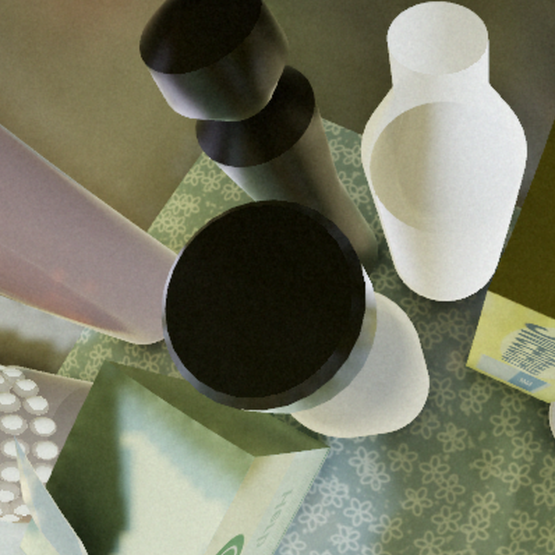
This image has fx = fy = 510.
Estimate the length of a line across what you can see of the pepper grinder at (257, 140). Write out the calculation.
Real size: about 3.5 cm
Edge pixels: (217, 164), (317, 106)
Apparent size = sqrt((317 - 217)^2 + (164 - 106)^2) = 116 px
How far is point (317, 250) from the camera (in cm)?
8.6
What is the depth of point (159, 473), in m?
0.154
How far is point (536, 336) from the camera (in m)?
0.128
